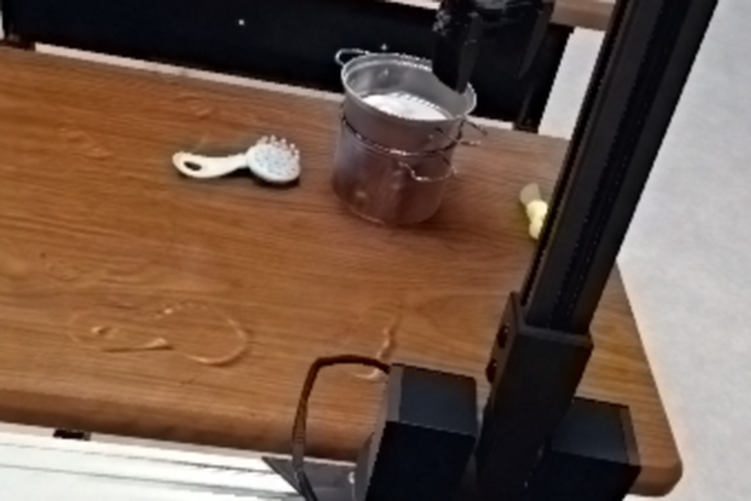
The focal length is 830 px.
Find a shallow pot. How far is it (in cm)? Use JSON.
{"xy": [413, 105], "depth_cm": 65.6}
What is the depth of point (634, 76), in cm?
21.7
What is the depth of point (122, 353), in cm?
51.0
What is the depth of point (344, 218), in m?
0.648
